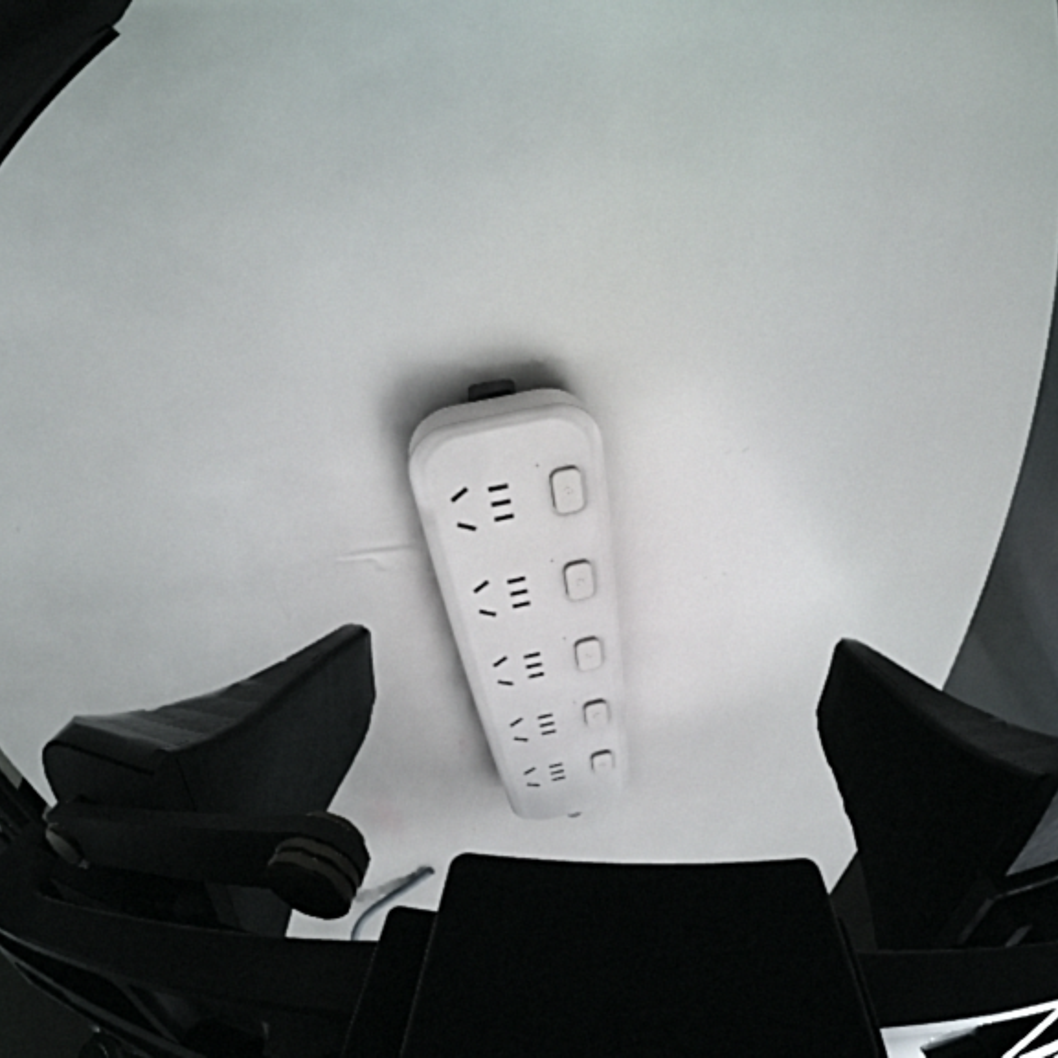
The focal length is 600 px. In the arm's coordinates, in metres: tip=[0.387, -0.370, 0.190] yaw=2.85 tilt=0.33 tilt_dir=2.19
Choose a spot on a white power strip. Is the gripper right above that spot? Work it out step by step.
White power strip: pixel (555, 748)
Going straight down, the gripper lands at: (520, 464)
Gap right in the image ≈ 0.013 m
Gap up in the image ≈ -0.159 m
Image right, in the arm's axes = (cos(yaw), sin(yaw)) = (cos(2.85), sin(2.85)) = (-0.958, 0.287)
Image up, in the arm's axes = (-sin(yaw), cos(yaw)) = (-0.287, -0.958)
Move = gap right × image right + gap up × image up = 0.013 × (-0.958, 0.287) + (-0.159) × (-0.287, -0.958) = (0.033, 0.156) m
Target = tip + move = (0.387, -0.370) + (0.033, 0.156) = (0.420, -0.214) m
Distance to move = √(0.033² + 0.156²) = 0.159 m
Lined up (within 0.02 m)? 0.159 ≥ 0.02, so no
